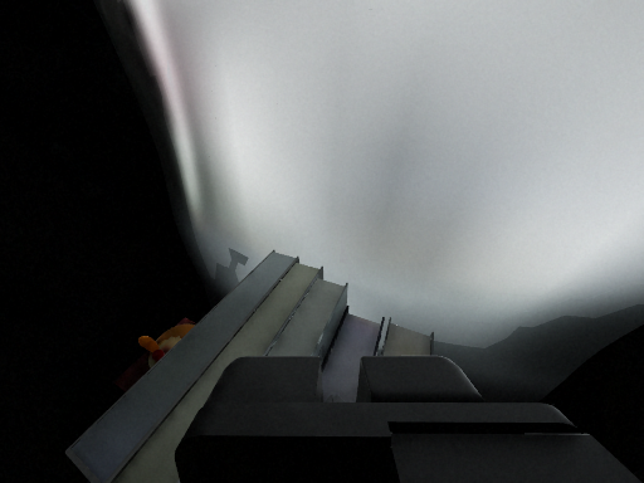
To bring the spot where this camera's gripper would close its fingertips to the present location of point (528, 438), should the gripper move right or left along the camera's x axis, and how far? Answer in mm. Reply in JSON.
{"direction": "right", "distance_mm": 22}

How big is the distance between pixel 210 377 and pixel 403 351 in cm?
13.5

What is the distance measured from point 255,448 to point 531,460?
0.04m

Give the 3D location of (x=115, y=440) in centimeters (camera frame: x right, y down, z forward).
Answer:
(-10.5, 10.1, 10.9)

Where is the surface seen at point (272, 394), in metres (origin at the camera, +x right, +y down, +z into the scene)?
(-0.009, 0.027, 0.038)

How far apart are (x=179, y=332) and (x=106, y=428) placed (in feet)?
0.54

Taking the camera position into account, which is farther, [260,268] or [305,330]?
[260,268]

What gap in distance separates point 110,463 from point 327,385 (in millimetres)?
115

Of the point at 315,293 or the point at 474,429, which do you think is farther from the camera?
the point at 315,293

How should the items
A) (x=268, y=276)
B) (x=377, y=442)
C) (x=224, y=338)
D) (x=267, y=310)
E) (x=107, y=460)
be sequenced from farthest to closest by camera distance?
(x=268, y=276) → (x=267, y=310) → (x=224, y=338) → (x=107, y=460) → (x=377, y=442)

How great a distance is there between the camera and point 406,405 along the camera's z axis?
3.4 centimetres

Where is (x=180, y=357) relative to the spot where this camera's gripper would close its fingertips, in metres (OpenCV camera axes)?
(-0.101, -0.022, 0.009)

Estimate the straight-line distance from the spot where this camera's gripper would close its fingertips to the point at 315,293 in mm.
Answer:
77

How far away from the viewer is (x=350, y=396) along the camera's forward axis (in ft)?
0.47

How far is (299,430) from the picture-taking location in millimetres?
31

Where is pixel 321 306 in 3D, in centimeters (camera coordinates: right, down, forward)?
(-0.1, 5.3, 17.5)

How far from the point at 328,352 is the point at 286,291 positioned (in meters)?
0.06

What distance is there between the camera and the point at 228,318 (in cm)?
16.7

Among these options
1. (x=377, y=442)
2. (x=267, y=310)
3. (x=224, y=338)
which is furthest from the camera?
(x=267, y=310)

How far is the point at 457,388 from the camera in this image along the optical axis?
0.04m

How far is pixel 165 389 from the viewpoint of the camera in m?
0.13

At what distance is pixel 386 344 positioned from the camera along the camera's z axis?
170mm

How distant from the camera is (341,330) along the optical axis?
0.18m

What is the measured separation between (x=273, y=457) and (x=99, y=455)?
145mm

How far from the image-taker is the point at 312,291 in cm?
18.9

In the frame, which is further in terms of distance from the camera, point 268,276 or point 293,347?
point 268,276

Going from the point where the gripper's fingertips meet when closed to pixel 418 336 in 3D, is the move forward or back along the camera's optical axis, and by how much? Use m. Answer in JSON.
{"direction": "forward", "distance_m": 0.040}
